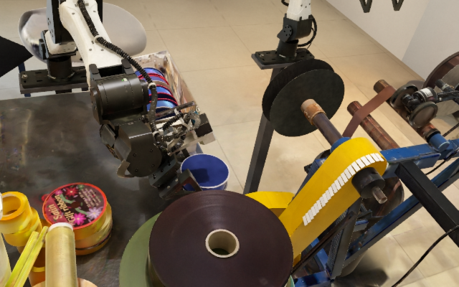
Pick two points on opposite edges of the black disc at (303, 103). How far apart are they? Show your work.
Actual size ≈ 21.9 cm
Opposite edges: (273, 128), (340, 76)
Size in the image = √((340 - 273)² + (128 - 76)²) = 85 px
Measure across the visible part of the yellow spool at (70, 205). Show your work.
Actual size ≈ 10.1 cm
Opposite edges: (49, 193), (103, 223)
Size in the image = √((103 - 49)² + (223 - 193)²) = 62 px
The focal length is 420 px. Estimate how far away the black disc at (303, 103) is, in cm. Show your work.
Distance = focal length × actual size / size in the image = 420 × 21.9 / 85 = 108.2 cm
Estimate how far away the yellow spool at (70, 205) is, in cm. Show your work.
Distance = focal length × actual size / size in the image = 420 × 10.1 / 62 = 68.4 cm
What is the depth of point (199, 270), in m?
0.50
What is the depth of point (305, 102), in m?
1.09
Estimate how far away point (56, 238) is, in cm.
59.3
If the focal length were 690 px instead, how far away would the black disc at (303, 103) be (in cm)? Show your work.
Distance = focal length × actual size / size in the image = 690 × 21.9 / 85 = 177.8 cm
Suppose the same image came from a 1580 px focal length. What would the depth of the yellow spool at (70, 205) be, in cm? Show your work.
Distance = focal length × actual size / size in the image = 1580 × 10.1 / 62 = 257.4 cm
